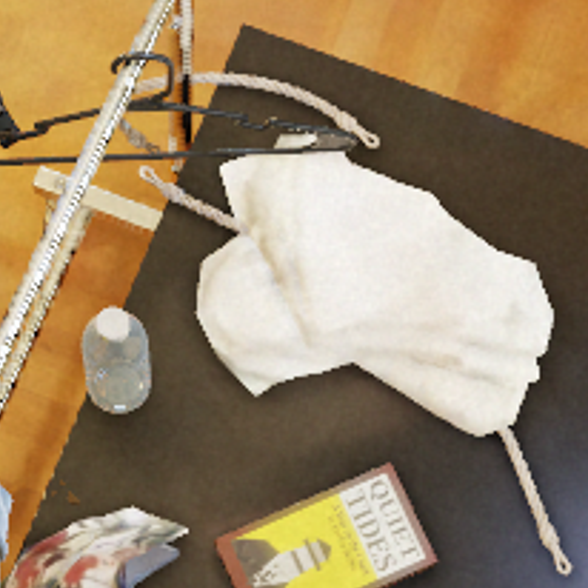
Question: In three-dimensional space, how far apart are the yellow book at 286,569 and the white cloth at 289,278? A rough figure will do.
Answer: Straight line: 28 centimeters.

Question: whats closer to the camera the surface at 115,289 or the black hanger at 321,132
Answer: The black hanger at 321,132 sits closer.

Question: Find the distance between the surface at 555,221 and the camera. A rough figure will do.
Answer: It's about 278 centimeters away.

Question: I'd like the distance from the camera to the white cloth at 289,278. A rough figure will do.
Answer: I'd estimate 270 centimeters.

